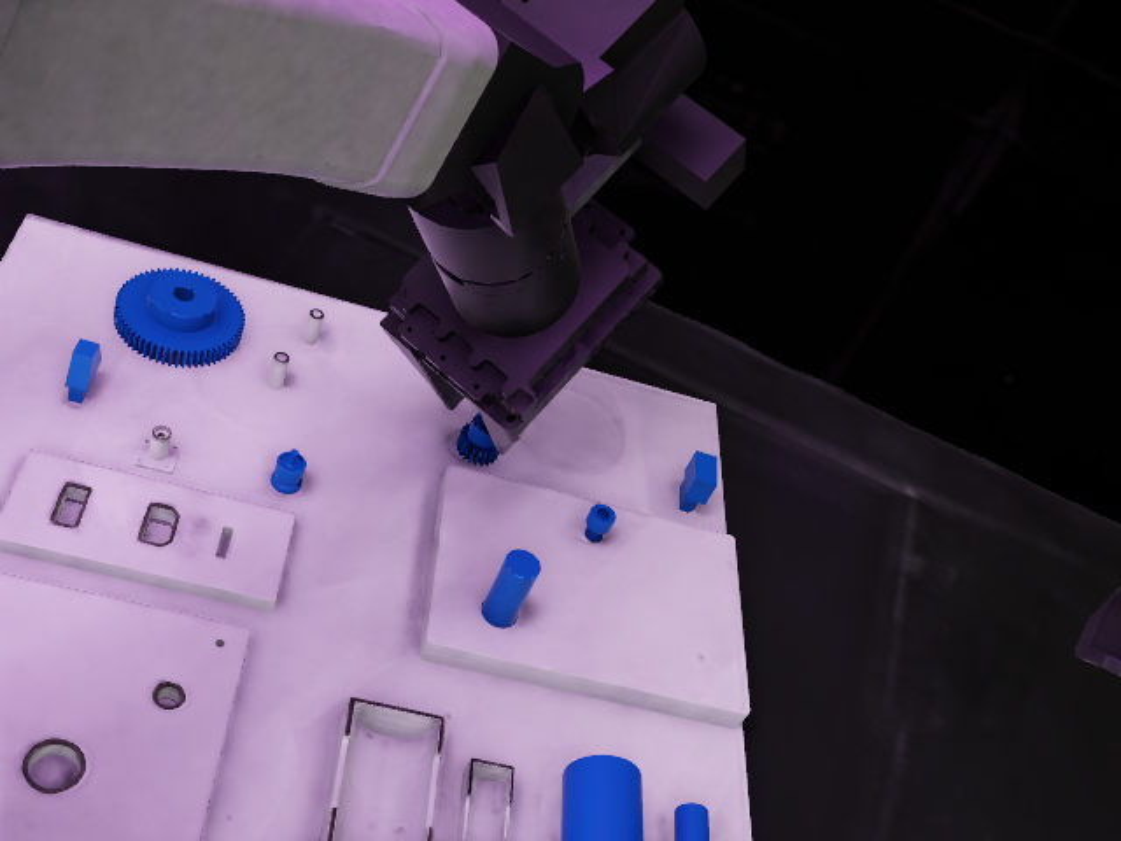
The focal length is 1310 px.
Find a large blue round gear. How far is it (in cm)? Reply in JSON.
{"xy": [193, 330], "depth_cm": 63.8}
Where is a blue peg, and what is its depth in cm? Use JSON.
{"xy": [505, 594], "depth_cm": 55.9}
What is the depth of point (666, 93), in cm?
48.1
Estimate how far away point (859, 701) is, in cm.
64.1
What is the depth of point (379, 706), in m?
0.52
